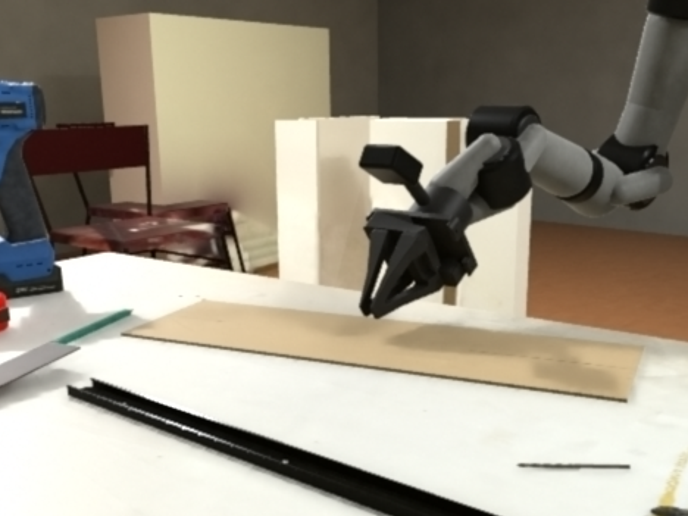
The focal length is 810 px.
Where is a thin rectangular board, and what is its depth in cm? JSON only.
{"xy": [384, 352], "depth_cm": 69.1}
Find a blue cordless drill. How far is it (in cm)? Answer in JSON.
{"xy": [3, 134], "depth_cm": 88.5}
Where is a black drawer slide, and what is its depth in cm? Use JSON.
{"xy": [334, 478], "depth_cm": 46.4}
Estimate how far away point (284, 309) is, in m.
0.835
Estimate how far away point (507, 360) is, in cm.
66.3
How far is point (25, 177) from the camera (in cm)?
90.9
